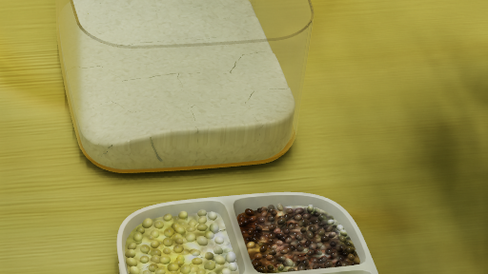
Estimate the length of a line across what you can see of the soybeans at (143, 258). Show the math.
Real span: about 2.3 cm
Edge pixels: (124, 255), (159, 262)
Span in pixels = sqrt((159 - 124)^2 + (262 - 255)^2) = 36 px
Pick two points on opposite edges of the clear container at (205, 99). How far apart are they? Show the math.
Real span: about 16.7 cm
Edge pixels: (64, 86), (304, 86)
Span in pixels = 304 - 64 = 240 px
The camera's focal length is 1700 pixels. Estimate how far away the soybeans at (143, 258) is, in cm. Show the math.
Depth = focal length * real span / span in pixels = 1700 * 2.3 / 36 = 108.6 cm
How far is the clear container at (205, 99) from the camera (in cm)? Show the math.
Depth = focal length * real span / span in pixels = 1700 * 16.7 / 240 = 118.3 cm
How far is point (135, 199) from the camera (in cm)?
116.5
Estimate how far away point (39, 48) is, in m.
1.295
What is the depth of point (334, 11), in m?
1.365
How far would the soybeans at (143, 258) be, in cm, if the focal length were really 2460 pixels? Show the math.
Depth = focal length * real span / span in pixels = 2460 * 2.3 / 36 = 157.2 cm
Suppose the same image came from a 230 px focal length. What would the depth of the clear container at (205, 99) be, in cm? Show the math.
Depth = focal length * real span / span in pixels = 230 * 16.7 / 240 = 16.0 cm
